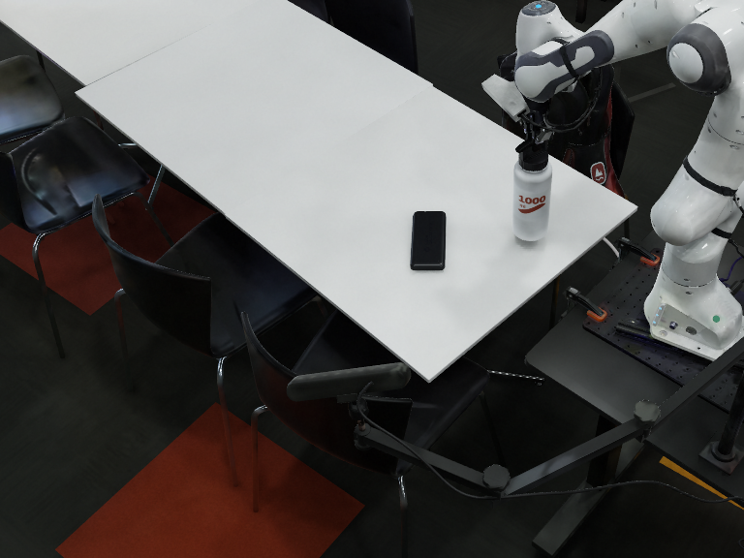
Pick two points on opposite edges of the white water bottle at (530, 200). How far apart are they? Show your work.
True size ~ 8.9 cm
Edge pixels: (512, 200), (550, 201)
Size in the image = sqrt((550 - 512)**2 + (201 - 200)**2) = 38 px
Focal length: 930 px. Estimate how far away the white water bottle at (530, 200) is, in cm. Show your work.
Depth = focal length * true size / size in the image = 930 * 8.9 / 38 = 217.8 cm
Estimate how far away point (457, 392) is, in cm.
233.1
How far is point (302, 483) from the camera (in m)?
2.700
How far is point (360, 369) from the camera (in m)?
1.284
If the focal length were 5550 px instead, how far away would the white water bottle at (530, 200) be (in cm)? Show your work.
Depth = focal length * true size / size in the image = 5550 * 8.9 / 38 = 1299.9 cm
